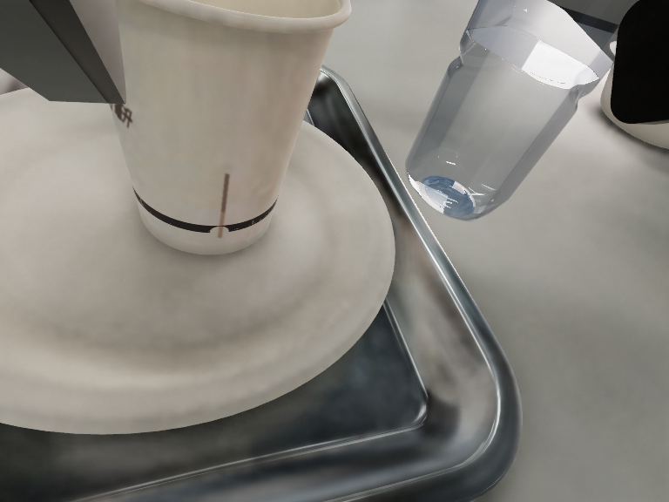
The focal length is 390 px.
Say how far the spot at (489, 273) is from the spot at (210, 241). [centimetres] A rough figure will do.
About 13 cm
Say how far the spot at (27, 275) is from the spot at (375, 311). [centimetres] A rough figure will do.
About 11 cm
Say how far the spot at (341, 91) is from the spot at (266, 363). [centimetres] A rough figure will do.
About 18 cm
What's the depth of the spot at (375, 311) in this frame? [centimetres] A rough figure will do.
About 14 cm
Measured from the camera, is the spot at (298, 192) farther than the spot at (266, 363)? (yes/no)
Yes
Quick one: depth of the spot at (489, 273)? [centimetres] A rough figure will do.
About 19 cm
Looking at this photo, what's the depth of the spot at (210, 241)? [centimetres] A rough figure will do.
About 14 cm
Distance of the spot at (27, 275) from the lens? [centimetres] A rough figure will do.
About 12 cm
